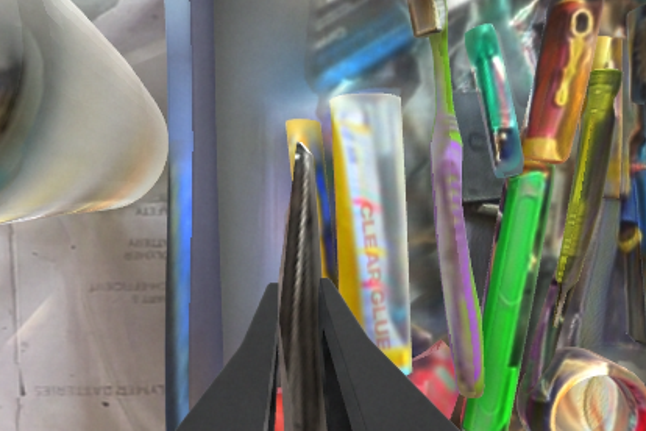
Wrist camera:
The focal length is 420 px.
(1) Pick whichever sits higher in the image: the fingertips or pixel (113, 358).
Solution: The fingertips.
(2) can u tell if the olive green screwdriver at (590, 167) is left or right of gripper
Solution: Right.
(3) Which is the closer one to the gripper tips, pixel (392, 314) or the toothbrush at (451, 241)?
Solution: Pixel (392, 314).
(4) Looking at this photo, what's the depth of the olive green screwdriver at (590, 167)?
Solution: Approximately 18.8cm.
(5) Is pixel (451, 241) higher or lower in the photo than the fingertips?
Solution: Higher.
